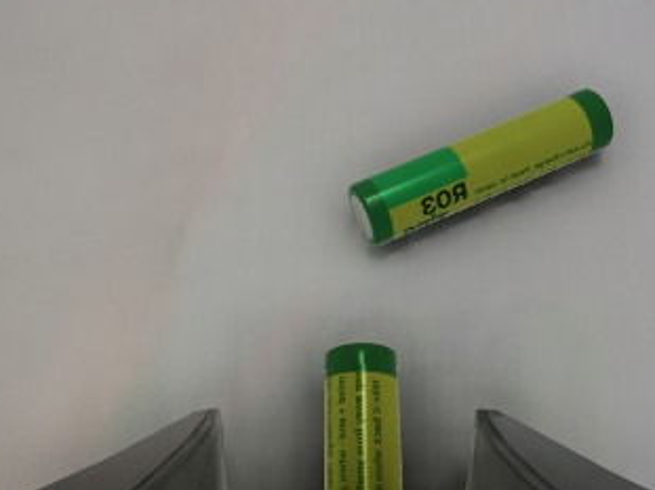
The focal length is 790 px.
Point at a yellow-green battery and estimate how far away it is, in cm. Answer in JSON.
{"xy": [536, 146], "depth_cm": 12.0}
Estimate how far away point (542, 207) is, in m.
0.127
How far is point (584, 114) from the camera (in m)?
0.122
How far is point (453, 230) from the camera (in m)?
0.125
